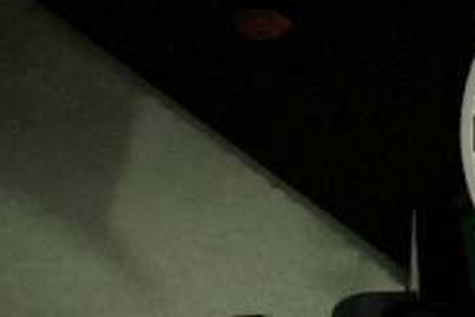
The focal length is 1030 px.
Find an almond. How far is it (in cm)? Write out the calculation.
Location: (262, 22)
Endpoints: (237, 24), (290, 24)
Span in pixels = 290 - 237 = 53 px
Physical span ≈ 1.8 cm
Depth = focal length × physical span / span in pixels = 1030 × 1.8 / 53 = 35.0 cm
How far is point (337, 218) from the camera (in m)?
0.391
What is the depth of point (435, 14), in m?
0.352
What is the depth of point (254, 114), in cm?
37.2
